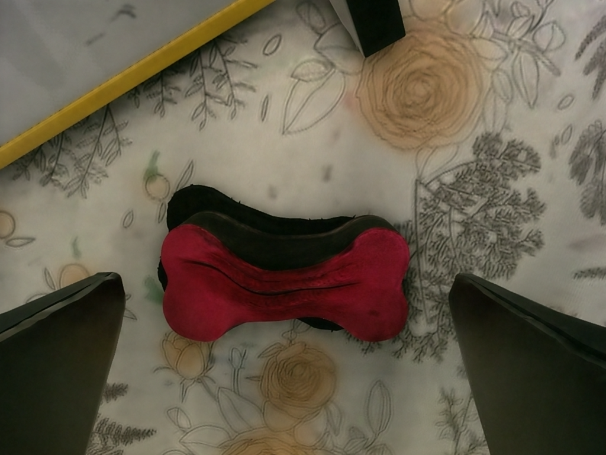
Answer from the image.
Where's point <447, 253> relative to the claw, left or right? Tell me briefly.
Relative to my fingers, point <447, 253> is on my right.

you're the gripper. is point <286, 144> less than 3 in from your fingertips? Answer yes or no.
Yes.

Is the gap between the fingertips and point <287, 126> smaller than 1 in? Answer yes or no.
No.

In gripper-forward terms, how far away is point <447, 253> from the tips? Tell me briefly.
Along the gripper's pointing direction, point <447, 253> lies ahead of the fingertips by 1.1 in.

